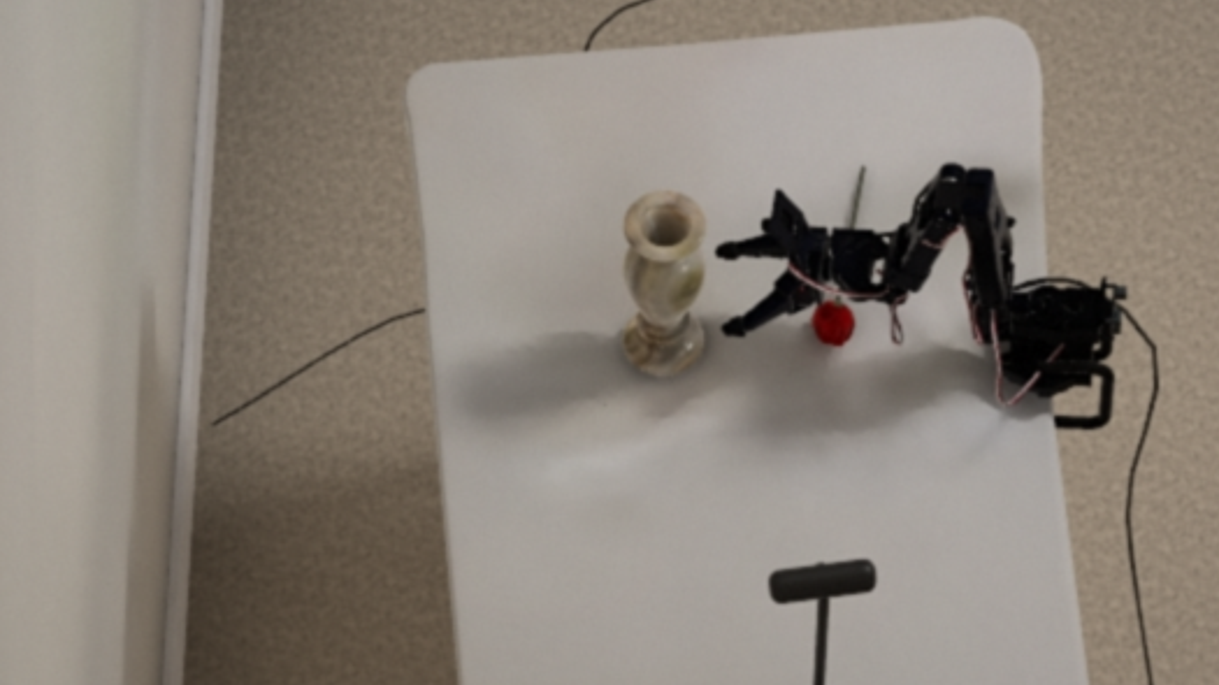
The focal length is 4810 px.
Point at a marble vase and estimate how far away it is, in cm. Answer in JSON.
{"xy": [674, 275], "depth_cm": 428.0}
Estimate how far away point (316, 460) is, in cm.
526.5
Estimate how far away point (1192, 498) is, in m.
5.249
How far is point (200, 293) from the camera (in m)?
5.319
